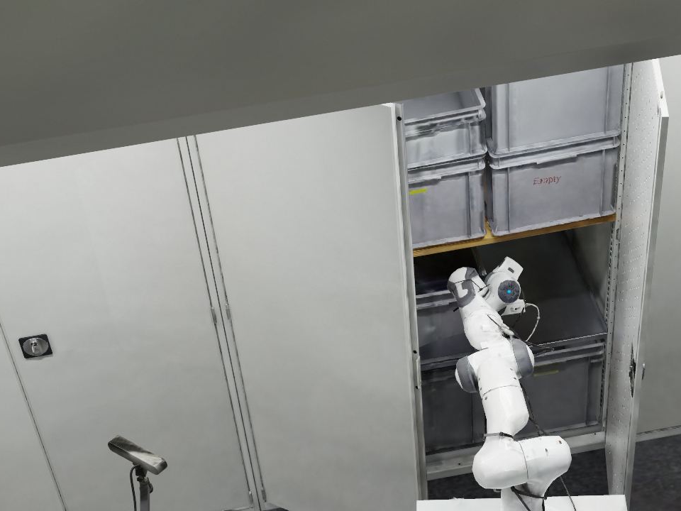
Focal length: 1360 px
The distance from the camera to the grey bin at (528, 181) is 4.10 m.
Seen from the camera, the open cabinet door at (636, 255) lies at a depth of 3.73 m.
Relative to the camera, point (372, 238) sits at a depth of 3.65 m.
Given point (84, 332) and point (369, 108), the farther one from the lens is point (84, 332).
The distance between the lens and point (661, 180) is 3.31 m.
